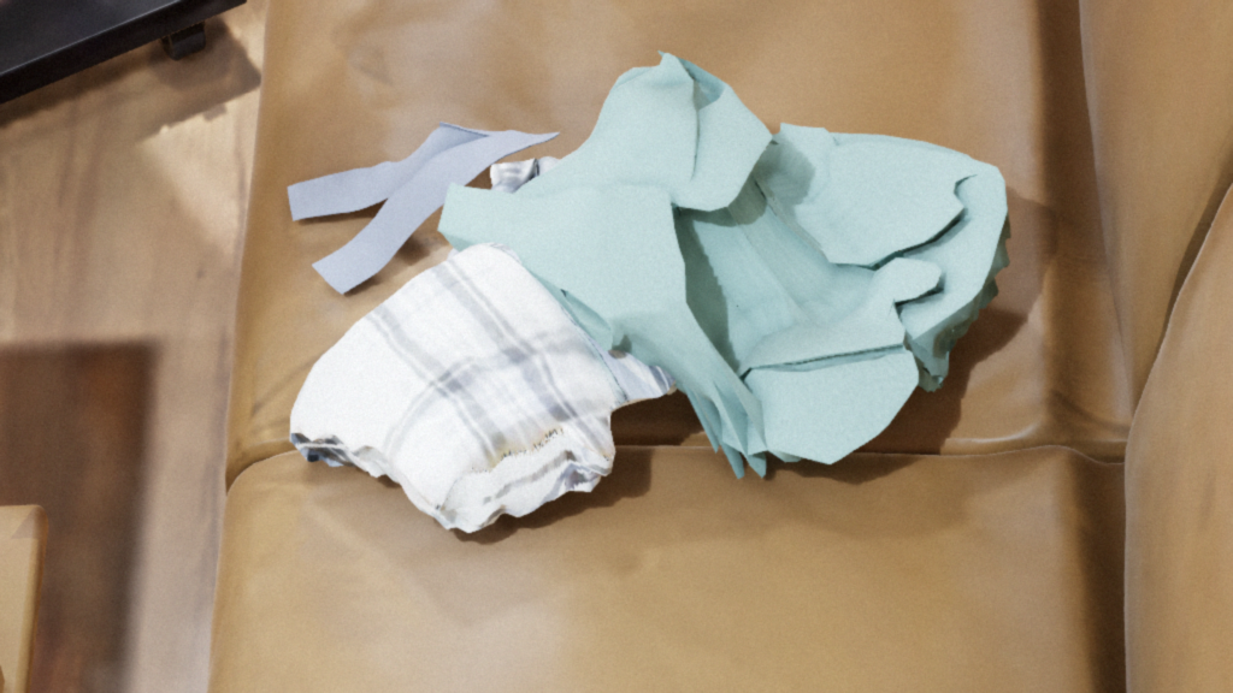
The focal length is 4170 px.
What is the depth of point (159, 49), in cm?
328.4
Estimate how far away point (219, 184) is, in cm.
318.2
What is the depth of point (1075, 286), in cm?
248.9
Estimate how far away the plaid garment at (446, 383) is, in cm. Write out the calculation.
Actual span: about 16.0 cm
Opposite edges: (362, 317), (581, 490)
Span in the image = sqrt((581 - 362)^2 + (490 - 317)^2) = 279 px
Depth = focal length * actual span / span in the image = 4170 * 16.0 / 279 = 239.1 cm
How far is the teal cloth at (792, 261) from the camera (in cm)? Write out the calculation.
Actual span: about 25.4 cm
Opposite edges: (602, 108), (943, 384)
Span in the image = sqrt((943 - 602)^2 + (384 - 108)^2) = 439 px
Depth = focal length * actual span / span in the image = 4170 * 25.4 / 439 = 241.3 cm
